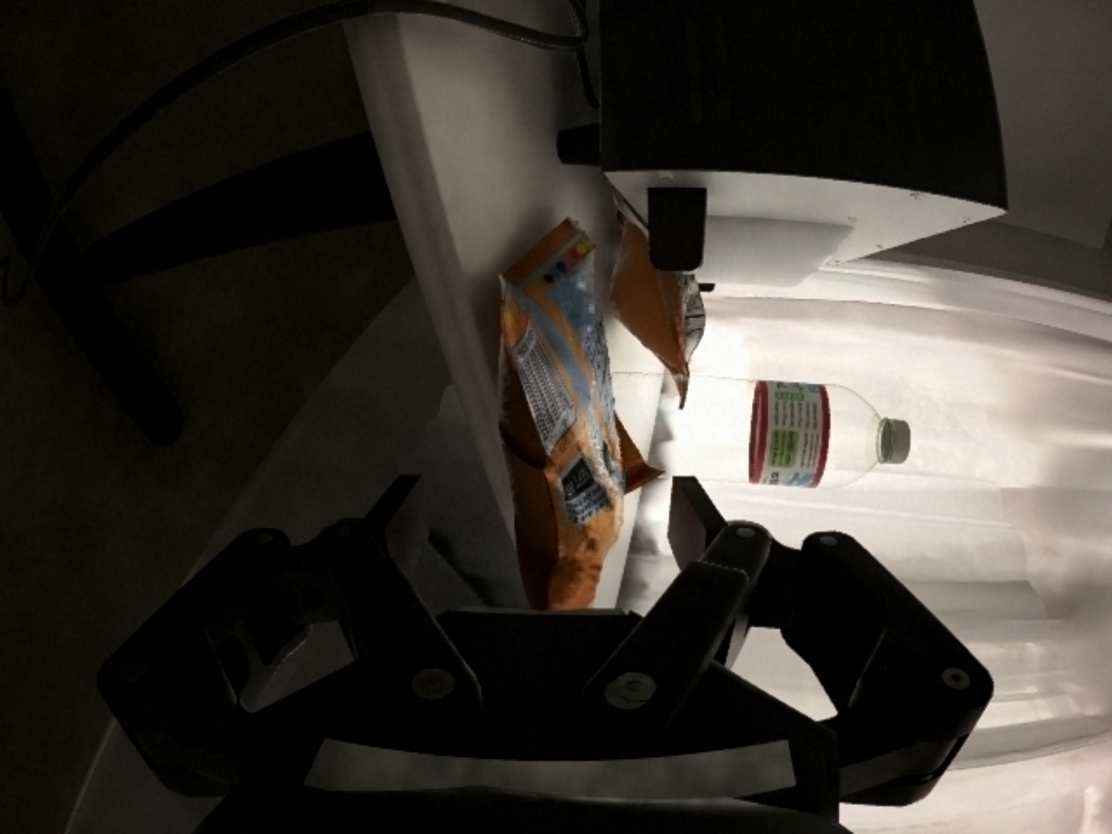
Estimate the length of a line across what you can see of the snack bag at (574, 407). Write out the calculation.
Physical size ≈ 12.1 cm
Endpoints: (549, 233), (600, 576)
Apparent size = √((600 − 549)² + (576 − 233)²) = 347 px
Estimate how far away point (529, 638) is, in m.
0.074
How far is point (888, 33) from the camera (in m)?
0.132
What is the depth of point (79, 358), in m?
0.492
